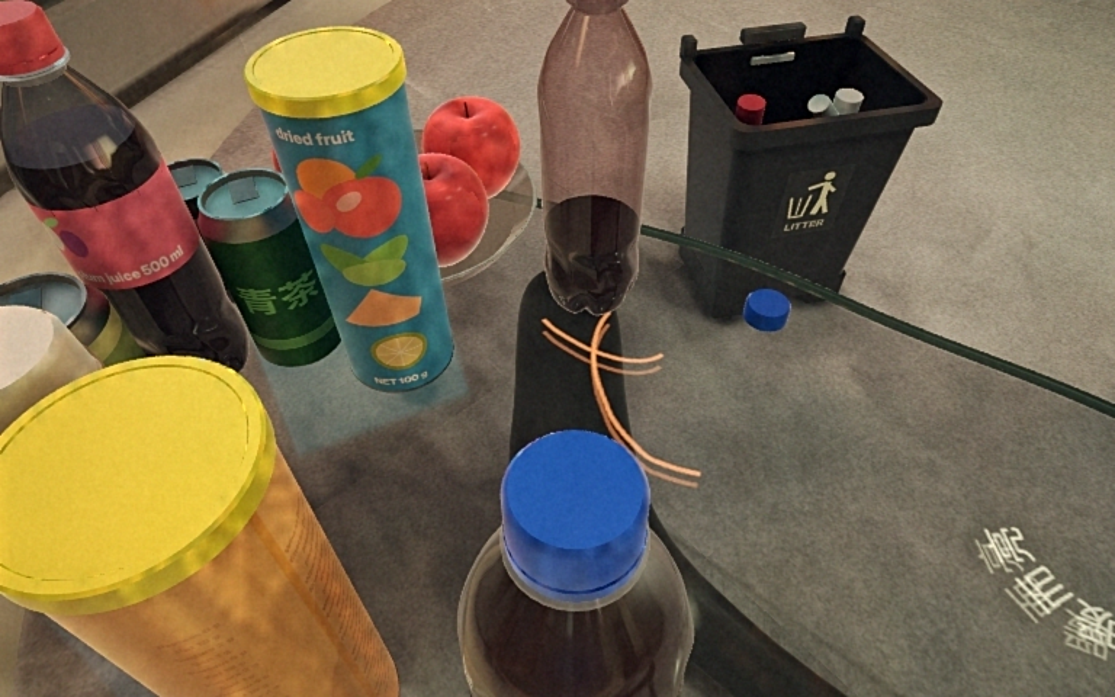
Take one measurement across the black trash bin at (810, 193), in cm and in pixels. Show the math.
Physical span ~ 26.6 cm
Endpoints: (689, 94), (894, 171)
Span in the image = sqrt((894 - 689)**2 + (171 - 94)**2) = 219 px
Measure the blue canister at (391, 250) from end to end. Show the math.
Physical span ~ 20.6 cm
Endpoints: (310, 29), (438, 377)
Span in the image = sqrt((438 - 310)**2 + (377 - 29)**2) = 371 px
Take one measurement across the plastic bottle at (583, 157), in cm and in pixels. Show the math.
Physical span ~ 6.2 cm
Endpoints: (540, 157), (647, 157)
Span in the image = 647 - 540 = 107 px
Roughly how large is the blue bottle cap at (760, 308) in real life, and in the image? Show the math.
Physical span ~ 2.9 cm
Endpoints: (745, 304), (788, 316)
Span in the image = sqrt((788 - 745)**2 + (316 - 304)**2) = 45 px
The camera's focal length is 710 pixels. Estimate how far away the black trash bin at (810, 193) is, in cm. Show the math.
Distance from the camera = focal length * physical span / span in the image = 710 * 26.6 / 219 = 86.2 cm
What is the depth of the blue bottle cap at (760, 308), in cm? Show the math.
Distance from the camera = focal length * physical span / span in the image = 710 * 2.9 / 45 = 45.8 cm
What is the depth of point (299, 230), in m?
0.398
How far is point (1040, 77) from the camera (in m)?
1.490
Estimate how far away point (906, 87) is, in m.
0.837
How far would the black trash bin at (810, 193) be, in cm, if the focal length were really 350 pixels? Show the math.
Distance from the camera = focal length * physical span / span in the image = 350 * 26.6 / 219 = 42.5 cm
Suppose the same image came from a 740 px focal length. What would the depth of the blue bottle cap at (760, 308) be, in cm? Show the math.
Distance from the camera = focal length * physical span / span in the image = 740 * 2.9 / 45 = 47.7 cm
